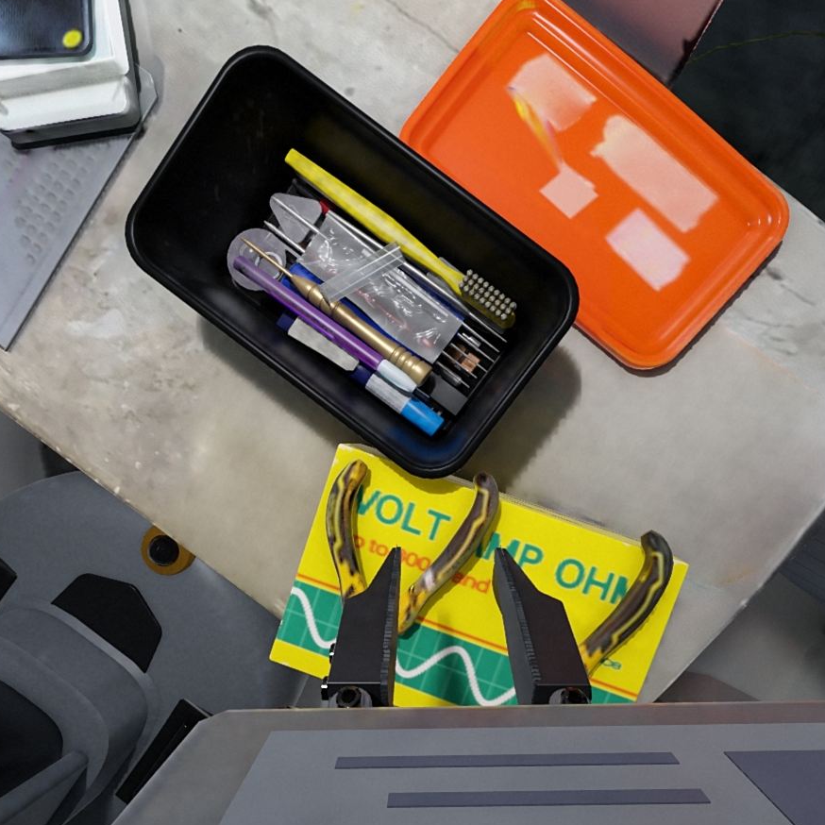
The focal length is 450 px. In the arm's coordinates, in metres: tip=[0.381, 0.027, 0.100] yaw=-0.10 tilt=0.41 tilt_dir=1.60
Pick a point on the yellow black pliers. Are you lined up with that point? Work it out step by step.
Yellow black pliers: pixel (459, 547)
Where the gripper would land: (448, 518)
Gap right in the picture ≈ 0.005 m
Gap up in the picture ≈ -0.012 m
Picture right, in the arm's axes = (cos(yaw), sin(yaw)) = (cos(-0.10), sin(-0.10)) = (0.995, -0.100)
Picture up, in the arm's axes = (-sin(yaw), cos(yaw)) = (0.100, 0.995)
Move = gap right × picture right + gap up × picture up = 0.005 × (0.995, -0.100) + (-0.012) × (0.100, 0.995) = (0.004, -0.012) m
Target = tip + move = (0.381, 0.027) + (0.004, -0.012) = (0.385, 0.015) m
Length of the move = √(0.004² + (-0.012)²) = 0.013 m
Lined up (within 0.02 m)? 0.013 < 0.02, so yes
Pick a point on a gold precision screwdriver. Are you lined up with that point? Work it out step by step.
Gold precision screwdriver: pixel (384, 350)
Where the gripper would land: (448, 518)
Gap right in the picture ≈ -0.034 m
Gap up in the picture ≈ 0.086 m
Picture right, in the arm's axes = (cos(yaw), sin(yaw)) = (cos(-0.10), sin(-0.10)) = (0.995, -0.100)
Picture up, in the arm's axes = (-sin(yaw), cos(yaw)) = (0.100, 0.995)
Move = gap right × picture right + gap up × picture up = -0.034 × (0.995, -0.100) + 0.086 × (0.100, 0.995) = (-0.025, 0.089) m
Target = tip + move = (0.381, 0.027) + (-0.025, 0.089) = (0.356, 0.116) m
Length of the move = √((-0.025)² + 0.089²) = 0.092 m
Lined up (within 0.02 m)? 0.092 ≥ 0.02, so no
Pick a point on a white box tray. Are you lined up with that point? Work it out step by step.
White box tray: pixel (105, 12)
Where the gripper would land: (448, 518)
Gap right in the picture ≈ -0.184 m
Gap up in the picture ≈ 0.269 m
Picture right, in the arm's axes = (cos(yaw), sin(yaw)) = (cos(-0.10), sin(-0.10)) = (0.995, -0.100)
Picture up, in the arm's axes = (-sin(yaw), cos(yaw)) = (0.100, 0.995)
Move = gap right × picture right + gap up × picture up = -0.184 × (0.995, -0.100) + 0.269 × (0.100, 0.995) = (-0.156, 0.286) m
Target = tip + move = (0.381, 0.027) + (-0.156, 0.286) = (0.225, 0.313) m
Length of the move = √((-0.156)² + 0.286²) = 0.326 m
Lined up (within 0.02 m)? 0.326 ≥ 0.02, so no
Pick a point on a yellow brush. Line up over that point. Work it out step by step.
Yellow brush: pixel (381, 221)
Where the gripper would land: (448, 518)
Gap right in the picture ≈ -0.035 m
Gap up in the picture ≈ 0.154 m
Picture right, in the arm's axes = (cos(yaw), sin(yaw)) = (cos(-0.10), sin(-0.10)) = (0.995, -0.100)
Picture up, in the arm's axes = (-sin(yaw), cos(yaw)) = (0.100, 0.995)
Move = gap right × picture right + gap up × picture up = -0.035 × (0.995, -0.100) + 0.154 × (0.100, 0.995) = (-0.019, 0.157) m
Target = tip + move = (0.381, 0.027) + (-0.019, 0.157) = (0.362, 0.184) m
Length of the move = √((-0.019)² + 0.157²) = 0.158 m
Lined up before the move (within 0.02 m)? 0.158 ≥ 0.02, so no
